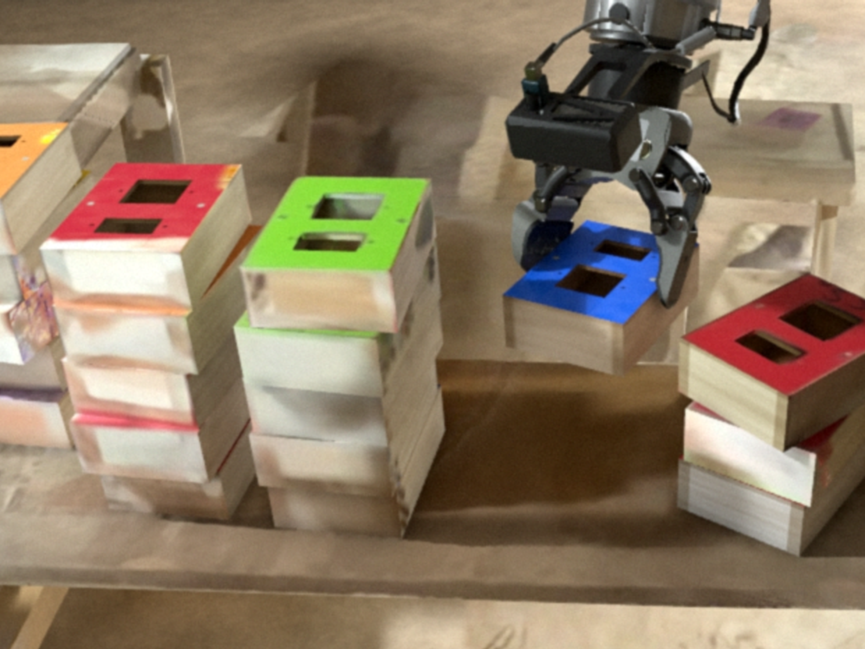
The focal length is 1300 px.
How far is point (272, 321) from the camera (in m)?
0.695
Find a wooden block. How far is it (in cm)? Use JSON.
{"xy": [185, 351], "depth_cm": 72.5}
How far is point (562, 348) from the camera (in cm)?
79.1
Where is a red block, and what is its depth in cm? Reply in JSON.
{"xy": [851, 348], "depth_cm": 72.8}
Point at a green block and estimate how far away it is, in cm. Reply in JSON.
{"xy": [312, 282], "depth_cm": 67.8}
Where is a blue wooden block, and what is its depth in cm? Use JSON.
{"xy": [602, 319], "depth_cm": 76.3}
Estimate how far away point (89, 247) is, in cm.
70.3
